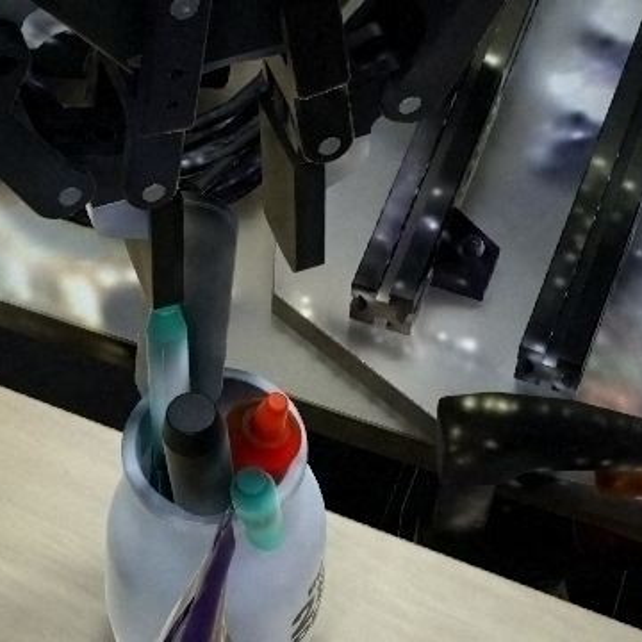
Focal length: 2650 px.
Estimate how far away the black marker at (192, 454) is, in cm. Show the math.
Actual span ≈ 1.7 cm
Edge pixels: (165, 459), (229, 449)
Span in the image = sqrt((229 - 165)^2 + (459 - 449)^2) = 65 px
Depth = focal length * actual span / span in the image = 2650 * 1.7 / 65 = 69.3 cm
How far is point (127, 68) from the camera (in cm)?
53.6
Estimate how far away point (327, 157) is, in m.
0.573
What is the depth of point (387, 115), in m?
0.569
